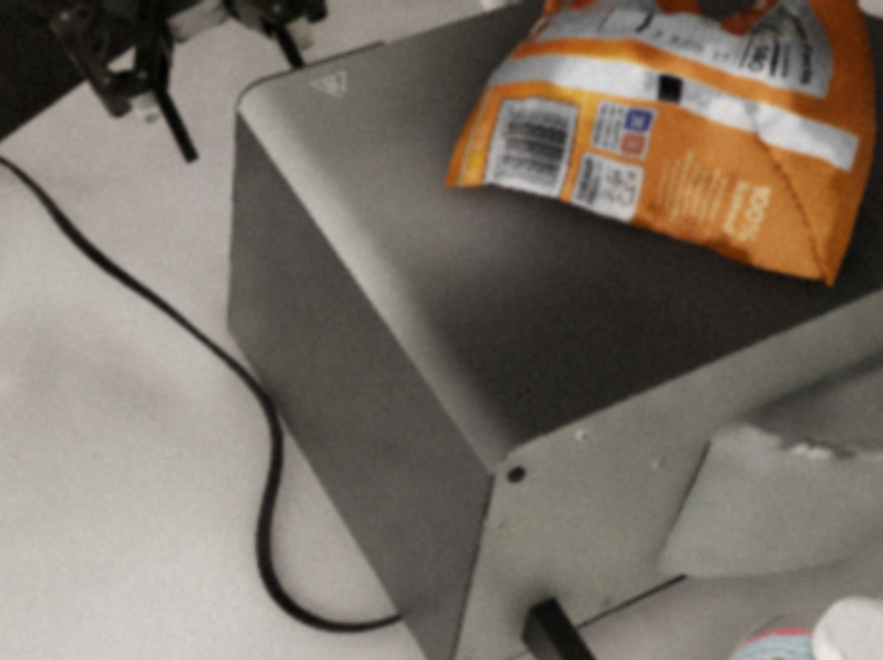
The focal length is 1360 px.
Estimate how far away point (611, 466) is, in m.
0.494
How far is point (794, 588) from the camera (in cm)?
64.9
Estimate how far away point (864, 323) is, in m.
0.509
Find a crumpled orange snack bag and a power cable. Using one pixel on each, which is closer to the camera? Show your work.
Crumpled orange snack bag: at (736, 96), depth: about 47.9 cm
Power cable: at (73, 231), depth: about 71.7 cm
Compare the depths: 47.9 < 71.7
Closer to the camera: crumpled orange snack bag
